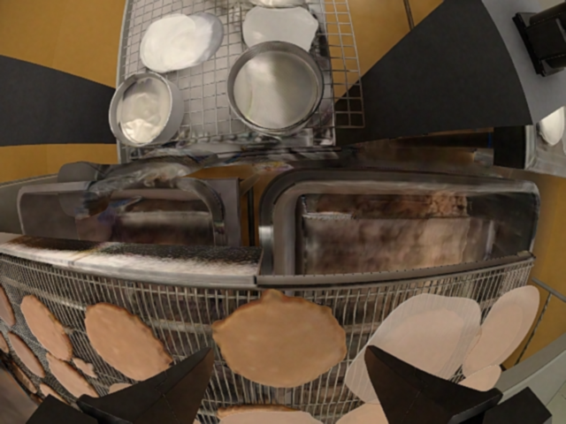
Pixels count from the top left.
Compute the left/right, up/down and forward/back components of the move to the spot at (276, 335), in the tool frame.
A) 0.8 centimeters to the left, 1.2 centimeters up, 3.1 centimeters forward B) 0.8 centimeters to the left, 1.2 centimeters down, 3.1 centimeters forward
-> B
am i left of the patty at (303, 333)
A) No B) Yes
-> B
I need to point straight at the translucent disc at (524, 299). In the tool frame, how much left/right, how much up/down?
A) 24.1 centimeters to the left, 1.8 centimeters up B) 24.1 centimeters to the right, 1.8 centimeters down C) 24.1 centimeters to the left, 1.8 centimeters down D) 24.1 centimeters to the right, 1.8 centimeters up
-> B
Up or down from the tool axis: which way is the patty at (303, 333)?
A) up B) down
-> B
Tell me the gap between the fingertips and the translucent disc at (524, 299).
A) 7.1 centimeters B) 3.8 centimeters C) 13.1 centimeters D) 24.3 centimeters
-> D
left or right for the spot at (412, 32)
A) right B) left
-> A
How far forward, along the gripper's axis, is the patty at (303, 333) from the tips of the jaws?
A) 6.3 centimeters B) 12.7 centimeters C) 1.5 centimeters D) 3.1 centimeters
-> D
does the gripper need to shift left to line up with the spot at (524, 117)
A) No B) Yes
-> A
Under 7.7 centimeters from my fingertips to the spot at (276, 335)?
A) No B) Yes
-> B
